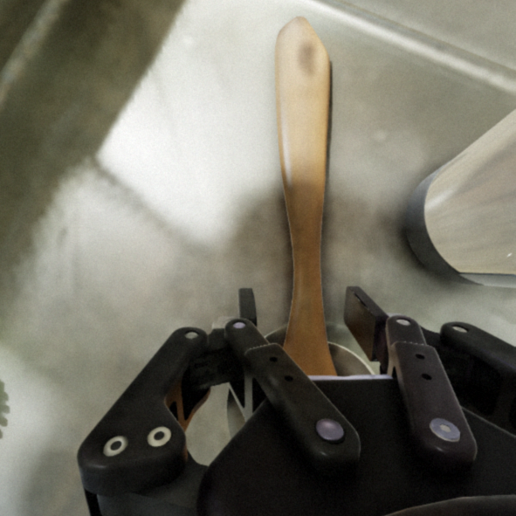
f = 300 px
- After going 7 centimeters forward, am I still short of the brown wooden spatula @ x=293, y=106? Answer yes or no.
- No
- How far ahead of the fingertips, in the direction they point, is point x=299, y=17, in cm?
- 8.0 centimeters
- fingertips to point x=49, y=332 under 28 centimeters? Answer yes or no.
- Yes
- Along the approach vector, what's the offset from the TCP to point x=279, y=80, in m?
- 0.064 meters
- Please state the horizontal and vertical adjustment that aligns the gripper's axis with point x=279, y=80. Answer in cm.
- Left by 0.6 centimeters; up by 12.4 centimeters
